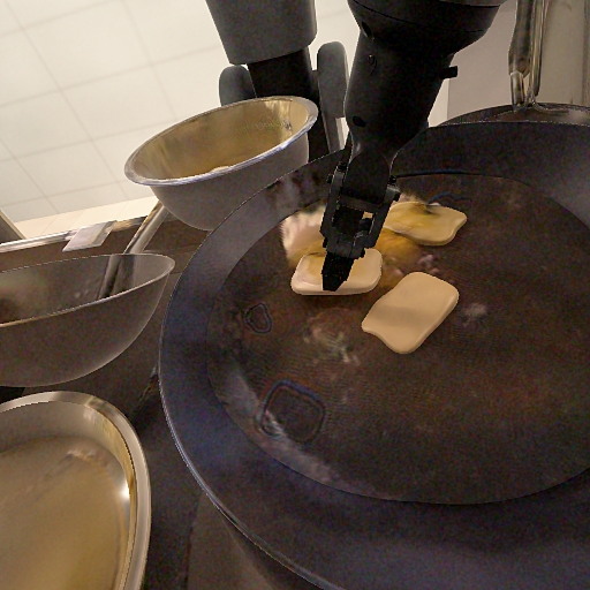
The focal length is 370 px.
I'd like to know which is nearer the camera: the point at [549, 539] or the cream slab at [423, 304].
point at [549, 539]
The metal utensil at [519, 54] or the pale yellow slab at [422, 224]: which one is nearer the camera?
pale yellow slab
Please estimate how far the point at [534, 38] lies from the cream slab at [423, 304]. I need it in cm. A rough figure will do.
50
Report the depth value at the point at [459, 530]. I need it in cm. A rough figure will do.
17
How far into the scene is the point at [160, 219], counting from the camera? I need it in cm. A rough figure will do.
65
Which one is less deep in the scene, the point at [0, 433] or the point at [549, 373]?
point at [549, 373]
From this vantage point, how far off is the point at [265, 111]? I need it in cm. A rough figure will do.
63
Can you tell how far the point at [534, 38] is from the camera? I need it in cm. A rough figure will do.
52
